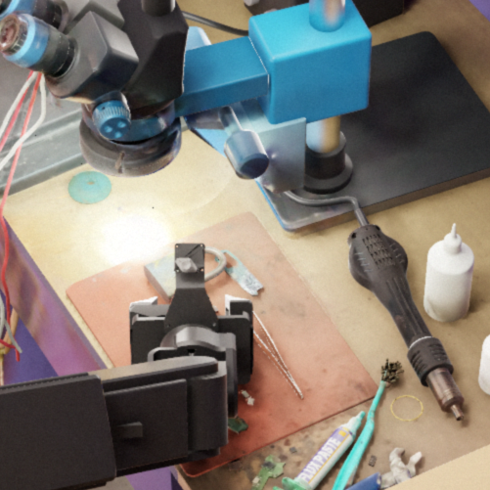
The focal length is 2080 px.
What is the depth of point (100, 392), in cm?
154.6
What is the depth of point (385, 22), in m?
2.186
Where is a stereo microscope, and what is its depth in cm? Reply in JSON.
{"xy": [372, 126], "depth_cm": 205.9}
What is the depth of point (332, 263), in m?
1.960
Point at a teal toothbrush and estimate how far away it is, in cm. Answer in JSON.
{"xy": [342, 481], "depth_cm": 178.1}
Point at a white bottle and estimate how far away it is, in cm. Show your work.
Pixel: (453, 280)
Endpoints: (425, 279), (471, 284)
Size in the image = √((471 - 425)² + (284 - 279)²) = 46 px
Real size ≈ 4.2 cm
Depth = focal length × real size / size in the image = 2080 × 4.2 / 46 = 189.9 cm
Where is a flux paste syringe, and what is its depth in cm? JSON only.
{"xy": [332, 448], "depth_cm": 179.4}
